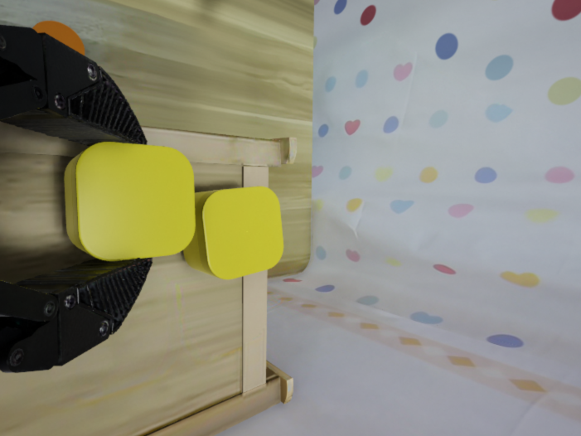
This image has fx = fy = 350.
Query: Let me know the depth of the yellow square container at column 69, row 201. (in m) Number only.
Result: 0.169
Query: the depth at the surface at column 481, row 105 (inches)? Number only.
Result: 21.9
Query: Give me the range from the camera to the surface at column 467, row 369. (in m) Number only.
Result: 0.299
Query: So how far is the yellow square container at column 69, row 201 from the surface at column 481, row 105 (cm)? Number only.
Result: 58.7
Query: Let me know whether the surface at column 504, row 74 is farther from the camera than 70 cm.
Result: no
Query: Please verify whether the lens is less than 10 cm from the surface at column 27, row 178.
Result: no
